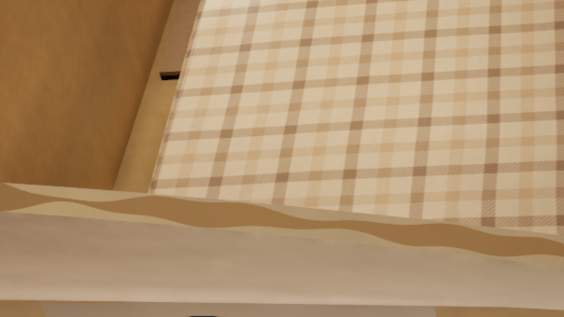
**Question:** Which is the more faraway one, the spot at pixel (185,182) or the spot at pixel (134,130)? Answer in JSON.
**Answer:** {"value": "spot at pixel (134,130)"}

**Question:** Which is the more faraway one, the spot at pixel (446,240) or the spot at pixel (9,306)? Answer in JSON.
**Answer:** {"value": "spot at pixel (9,306)"}

**Question:** I need to know if the spot at pixel (442,23) is closer than 7 in to the camera. Answer in JSON.
**Answer:** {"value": false}

**Question:** 30 in — is the spot at pixel (219,30) closer than that to the camera? Answer in JSON.
**Answer:** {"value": true}

**Question:** depth of the spot at pixel (300,73)
(Unit: inches) Answer in JSON.
**Answer:** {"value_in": 11.9}

**Question:** What's the spatial distance between the spot at pixel (219,30) and the spot at pixel (185,182) (inches)? Answer in JSON.
**Answer:** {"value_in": 1.9}

